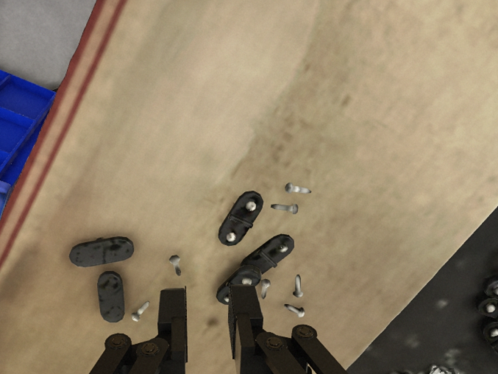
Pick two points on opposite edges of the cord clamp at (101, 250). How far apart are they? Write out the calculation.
Actual span ~ 2.4 cm
Opposite edges: (69, 256), (133, 245)
Span in pixels = sqrt((133 - 69)**2 + (256 - 245)**2) = 65 px
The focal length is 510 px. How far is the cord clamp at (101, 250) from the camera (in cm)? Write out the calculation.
Distance from the camera = focal length * actual span / span in pixels = 510 * 2.4 / 65 = 18.8 cm
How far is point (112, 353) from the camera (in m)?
0.142
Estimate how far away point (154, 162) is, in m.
0.174
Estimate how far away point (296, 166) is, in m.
0.176
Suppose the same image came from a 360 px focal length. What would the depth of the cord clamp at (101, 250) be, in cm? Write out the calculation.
Distance from the camera = focal length * actual span / span in pixels = 360 * 2.4 / 65 = 13.3 cm
